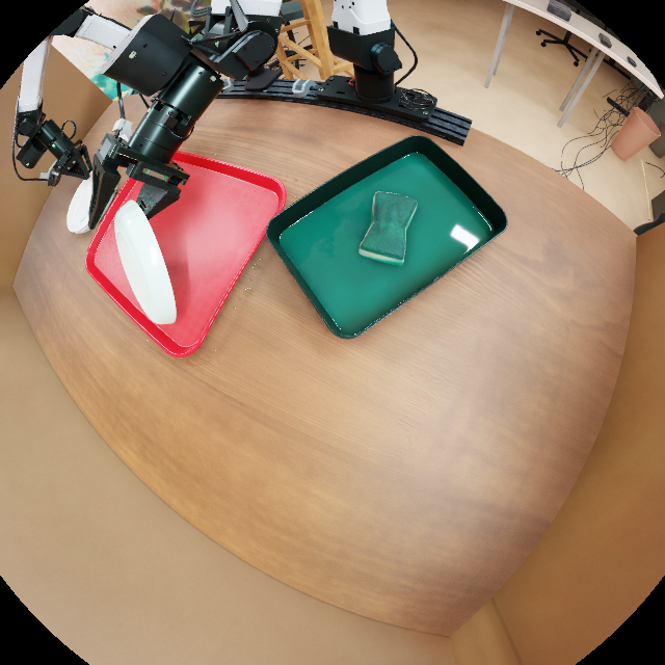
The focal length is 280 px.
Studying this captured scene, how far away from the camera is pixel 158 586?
20.3cm

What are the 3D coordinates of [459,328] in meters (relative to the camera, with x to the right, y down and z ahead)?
(0.157, -0.004, 0.325)

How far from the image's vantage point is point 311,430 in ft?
1.112

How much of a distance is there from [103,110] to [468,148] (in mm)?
1212

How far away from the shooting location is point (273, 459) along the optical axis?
0.342 m

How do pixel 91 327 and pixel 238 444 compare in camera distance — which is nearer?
pixel 238 444

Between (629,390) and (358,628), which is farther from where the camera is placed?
(358,628)

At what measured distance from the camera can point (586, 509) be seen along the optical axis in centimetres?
21.6

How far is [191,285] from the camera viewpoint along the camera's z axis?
1.267ft

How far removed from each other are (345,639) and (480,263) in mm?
564

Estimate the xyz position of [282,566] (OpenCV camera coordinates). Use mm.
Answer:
(-76, 353, 320)

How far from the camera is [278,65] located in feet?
4.626

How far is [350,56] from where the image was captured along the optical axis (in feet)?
0.818

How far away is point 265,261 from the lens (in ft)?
1.228

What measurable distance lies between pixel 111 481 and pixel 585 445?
2.417 feet

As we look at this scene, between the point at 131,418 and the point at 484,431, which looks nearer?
the point at 484,431

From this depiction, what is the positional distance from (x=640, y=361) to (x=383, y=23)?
569 mm
